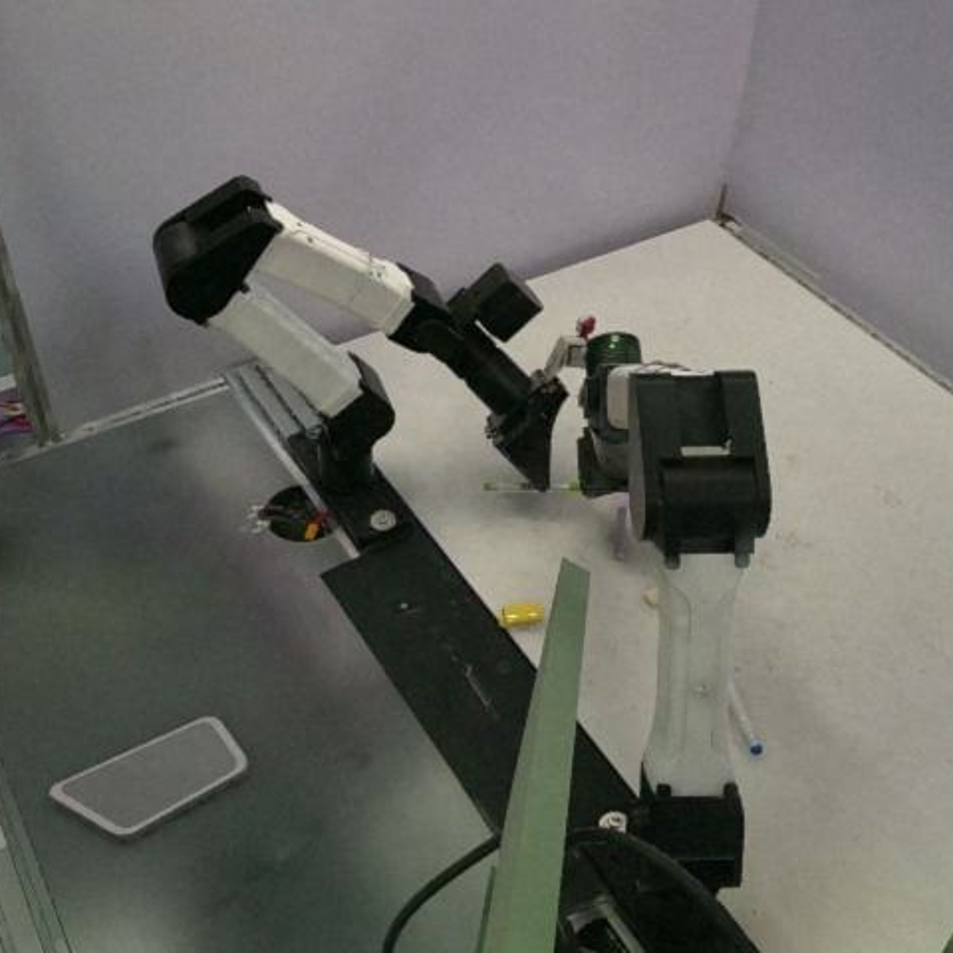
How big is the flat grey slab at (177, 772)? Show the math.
True span ≈ 15.7 cm
Edge pixels: (79, 817), (237, 746)
Span in pixels = √((237 − 79)² + (817 − 746)²) = 173 px
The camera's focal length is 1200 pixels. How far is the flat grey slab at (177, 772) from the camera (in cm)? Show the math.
Depth = focal length × true span ÷ span in pixels = 1200 × 15.7 ÷ 173 = 108.9 cm
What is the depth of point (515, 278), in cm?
128.7
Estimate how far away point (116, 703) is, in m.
1.206
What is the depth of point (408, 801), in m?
1.121
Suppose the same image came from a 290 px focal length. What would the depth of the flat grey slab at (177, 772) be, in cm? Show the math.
Depth = focal length × true span ÷ span in pixels = 290 × 15.7 ÷ 173 = 26.3 cm
